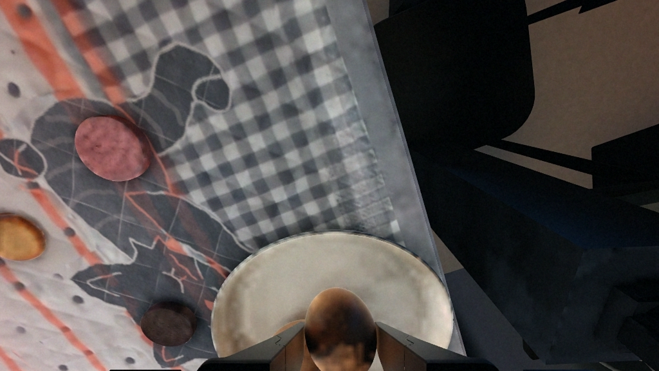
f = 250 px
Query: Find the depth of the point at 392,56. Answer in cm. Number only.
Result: 65.8
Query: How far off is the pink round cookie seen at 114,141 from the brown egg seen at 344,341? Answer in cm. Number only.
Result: 19.2
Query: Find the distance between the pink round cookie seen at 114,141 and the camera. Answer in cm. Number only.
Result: 16.7
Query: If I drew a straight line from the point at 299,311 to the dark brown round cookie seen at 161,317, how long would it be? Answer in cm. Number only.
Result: 11.8
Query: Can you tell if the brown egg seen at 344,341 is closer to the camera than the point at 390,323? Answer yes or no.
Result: yes
